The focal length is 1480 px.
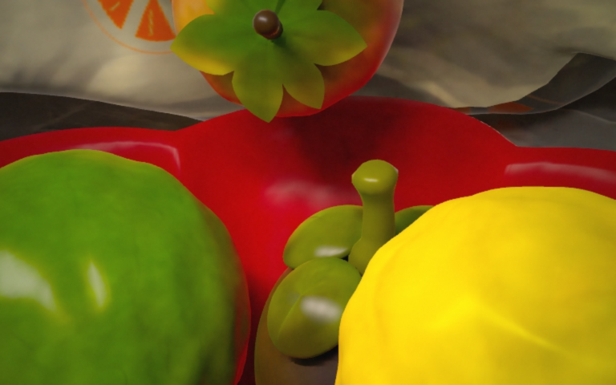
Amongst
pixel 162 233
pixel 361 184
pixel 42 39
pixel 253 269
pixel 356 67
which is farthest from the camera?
pixel 42 39

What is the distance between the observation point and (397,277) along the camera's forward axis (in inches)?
9.17

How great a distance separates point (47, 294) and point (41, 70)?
0.165 metres

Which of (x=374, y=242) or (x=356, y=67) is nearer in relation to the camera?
(x=374, y=242)

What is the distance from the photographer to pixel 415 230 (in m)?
0.244

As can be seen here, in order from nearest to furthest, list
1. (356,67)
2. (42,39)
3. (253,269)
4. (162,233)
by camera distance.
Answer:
(162,233) < (356,67) < (253,269) < (42,39)

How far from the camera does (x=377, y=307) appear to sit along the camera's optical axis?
0.233 m

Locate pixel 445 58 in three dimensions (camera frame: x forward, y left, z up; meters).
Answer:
(0.439, -0.041, 0.040)

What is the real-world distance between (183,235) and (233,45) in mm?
45

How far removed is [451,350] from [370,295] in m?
0.020

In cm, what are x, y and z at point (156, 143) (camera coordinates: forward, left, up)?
(37.0, 3.8, 1.2)

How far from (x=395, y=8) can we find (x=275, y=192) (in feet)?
0.214

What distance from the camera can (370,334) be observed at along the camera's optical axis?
0.233m

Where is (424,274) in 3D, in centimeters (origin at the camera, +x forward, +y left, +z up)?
(22.9, -1.8, -1.3)

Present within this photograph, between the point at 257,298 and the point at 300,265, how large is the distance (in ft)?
0.239

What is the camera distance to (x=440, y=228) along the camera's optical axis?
23.6cm

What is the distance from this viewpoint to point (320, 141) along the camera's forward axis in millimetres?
372

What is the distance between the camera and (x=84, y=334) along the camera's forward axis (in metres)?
0.287

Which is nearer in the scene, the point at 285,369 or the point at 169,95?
the point at 285,369

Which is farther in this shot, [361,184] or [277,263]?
[277,263]

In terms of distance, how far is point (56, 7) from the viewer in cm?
43.3

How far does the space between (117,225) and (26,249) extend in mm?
18

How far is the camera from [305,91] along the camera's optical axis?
32.3 cm
